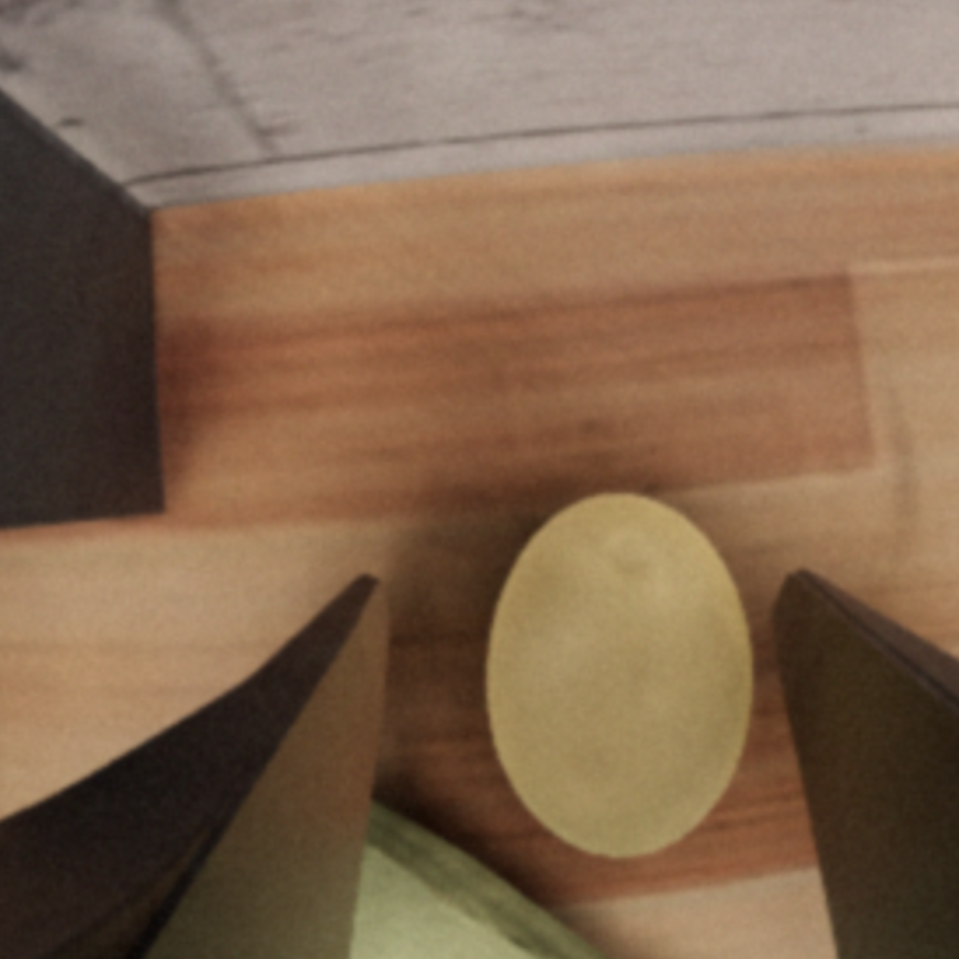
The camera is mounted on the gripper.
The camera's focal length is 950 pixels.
Prompt: How wide is the yellow potato where the fingers would close on it?
Response: 32 millimeters

Prompt: Could you estimate how far the yellow potato is from the camera?
Response: 100 millimeters

